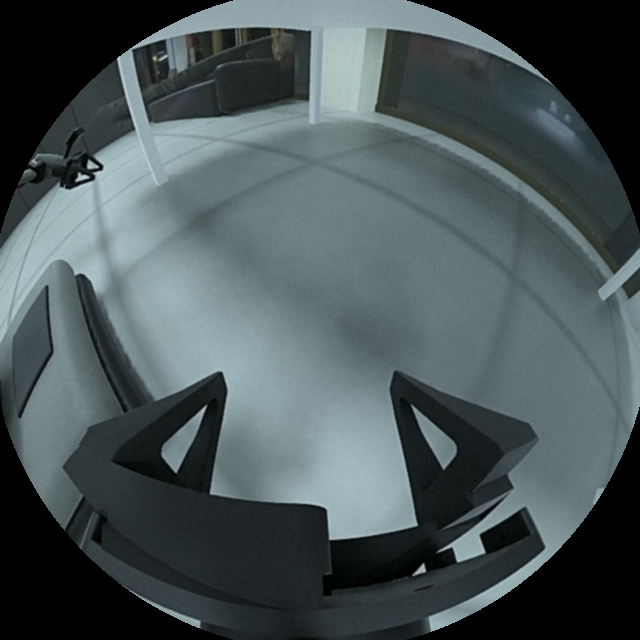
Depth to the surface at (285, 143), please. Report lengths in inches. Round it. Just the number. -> 34
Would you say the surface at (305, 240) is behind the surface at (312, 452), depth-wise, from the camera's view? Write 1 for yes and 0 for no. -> 1
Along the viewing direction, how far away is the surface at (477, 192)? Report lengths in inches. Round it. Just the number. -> 29
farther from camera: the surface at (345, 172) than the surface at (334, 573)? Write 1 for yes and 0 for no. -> 1
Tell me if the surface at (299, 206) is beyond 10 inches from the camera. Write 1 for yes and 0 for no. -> 1
